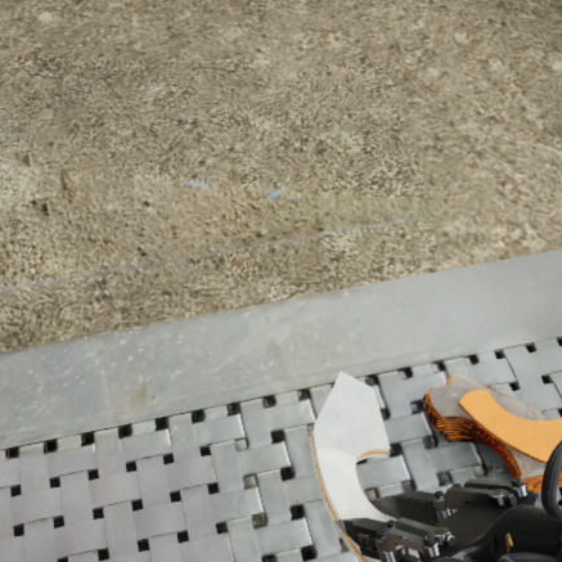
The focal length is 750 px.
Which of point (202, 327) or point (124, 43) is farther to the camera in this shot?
point (124, 43)

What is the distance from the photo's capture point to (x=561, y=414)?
748mm

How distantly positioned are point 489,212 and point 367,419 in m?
0.826

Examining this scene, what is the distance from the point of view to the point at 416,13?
161.1 centimetres

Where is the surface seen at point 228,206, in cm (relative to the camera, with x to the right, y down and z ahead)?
(-9.1, -12.9, 129.3)

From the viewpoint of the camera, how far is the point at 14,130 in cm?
133.4

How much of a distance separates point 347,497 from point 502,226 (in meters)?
0.885

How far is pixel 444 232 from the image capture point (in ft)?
4.302

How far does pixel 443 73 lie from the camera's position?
151.9 cm

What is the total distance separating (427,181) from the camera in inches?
53.79

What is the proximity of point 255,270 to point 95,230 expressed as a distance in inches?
10.84

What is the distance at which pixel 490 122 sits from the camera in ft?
4.787

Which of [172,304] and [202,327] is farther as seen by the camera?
[172,304]

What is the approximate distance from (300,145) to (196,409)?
0.781 meters

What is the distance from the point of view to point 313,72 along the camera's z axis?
148.7 cm

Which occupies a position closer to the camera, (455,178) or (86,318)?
(86,318)

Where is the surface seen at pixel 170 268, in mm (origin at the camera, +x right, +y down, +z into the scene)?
(-180, -21, 1216)
